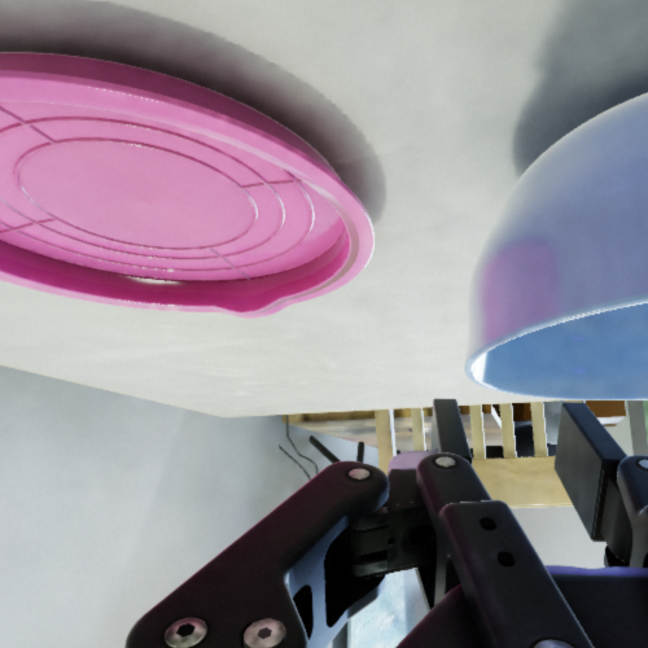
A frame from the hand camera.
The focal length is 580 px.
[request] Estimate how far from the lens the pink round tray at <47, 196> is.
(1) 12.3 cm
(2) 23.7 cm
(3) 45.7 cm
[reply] 2
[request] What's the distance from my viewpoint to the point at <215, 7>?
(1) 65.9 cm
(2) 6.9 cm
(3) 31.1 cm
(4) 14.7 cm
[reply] 4
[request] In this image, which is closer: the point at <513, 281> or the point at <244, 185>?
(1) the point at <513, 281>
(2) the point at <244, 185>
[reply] 1
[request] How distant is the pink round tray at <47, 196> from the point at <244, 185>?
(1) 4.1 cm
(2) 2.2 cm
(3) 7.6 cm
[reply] 3
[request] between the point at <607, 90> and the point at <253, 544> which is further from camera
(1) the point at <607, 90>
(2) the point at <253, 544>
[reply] 1
